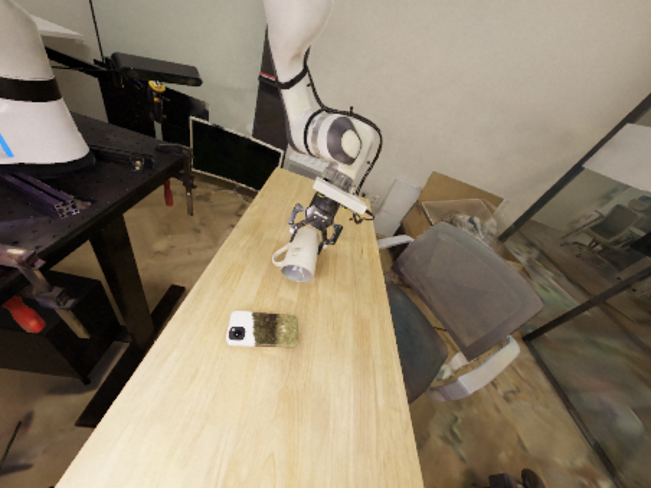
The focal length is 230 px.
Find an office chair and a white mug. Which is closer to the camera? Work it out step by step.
Office chair: at (442, 279), depth ≈ 96.5 cm
White mug: at (304, 252), depth ≈ 55.8 cm
Depths: 55.8 < 96.5
Closer: white mug
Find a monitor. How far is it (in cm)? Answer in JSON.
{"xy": [213, 157], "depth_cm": 186.3}
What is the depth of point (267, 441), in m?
0.36
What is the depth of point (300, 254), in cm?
55.2
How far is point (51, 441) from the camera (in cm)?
71.0
